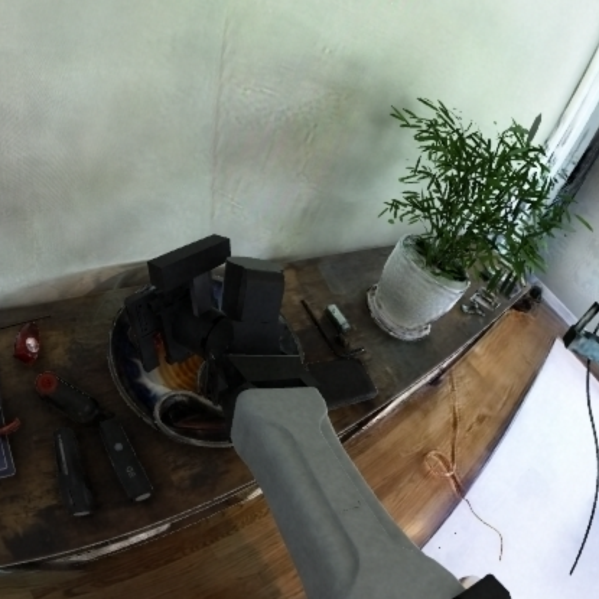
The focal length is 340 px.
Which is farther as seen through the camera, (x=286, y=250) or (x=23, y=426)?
(x=286, y=250)

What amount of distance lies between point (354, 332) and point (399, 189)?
15.56 inches

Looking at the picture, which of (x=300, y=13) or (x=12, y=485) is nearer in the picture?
(x=12, y=485)

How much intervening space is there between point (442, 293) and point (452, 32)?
522mm

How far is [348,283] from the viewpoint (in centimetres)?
76.5

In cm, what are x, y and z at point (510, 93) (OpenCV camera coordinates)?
(62.4, -59.6, 74.9)

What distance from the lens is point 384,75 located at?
49.8 cm

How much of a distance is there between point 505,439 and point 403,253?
1.624 m

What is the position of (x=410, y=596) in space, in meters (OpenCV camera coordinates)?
(0.047, 0.134, 0.108)

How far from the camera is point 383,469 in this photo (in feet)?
4.187

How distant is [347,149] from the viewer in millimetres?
597

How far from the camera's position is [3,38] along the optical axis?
0.177 metres

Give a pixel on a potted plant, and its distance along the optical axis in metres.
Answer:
(412, 305), 0.625 metres

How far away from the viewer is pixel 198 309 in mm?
350

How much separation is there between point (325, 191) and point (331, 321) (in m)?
0.255

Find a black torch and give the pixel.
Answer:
(71,462)

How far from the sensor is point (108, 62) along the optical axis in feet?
0.894

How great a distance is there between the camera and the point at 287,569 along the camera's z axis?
0.887 metres
